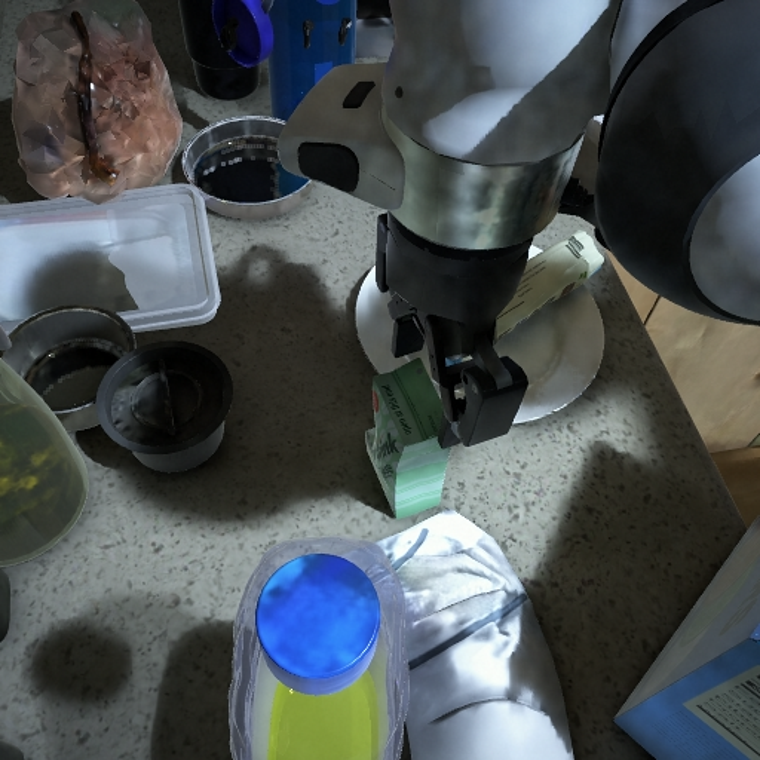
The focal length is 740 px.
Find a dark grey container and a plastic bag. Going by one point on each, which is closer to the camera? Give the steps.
Dark grey container: pixel (168, 408), depth ≈ 54.9 cm
Plastic bag: pixel (95, 77), depth ≈ 66.2 cm
Comparison: 54.9 < 66.2
Closer: dark grey container
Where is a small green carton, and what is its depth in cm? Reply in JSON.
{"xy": [414, 419], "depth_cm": 49.1}
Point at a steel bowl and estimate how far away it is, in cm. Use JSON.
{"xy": [227, 156], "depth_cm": 79.8}
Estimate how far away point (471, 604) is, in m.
0.49
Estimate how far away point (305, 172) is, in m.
0.34
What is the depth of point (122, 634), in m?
0.51
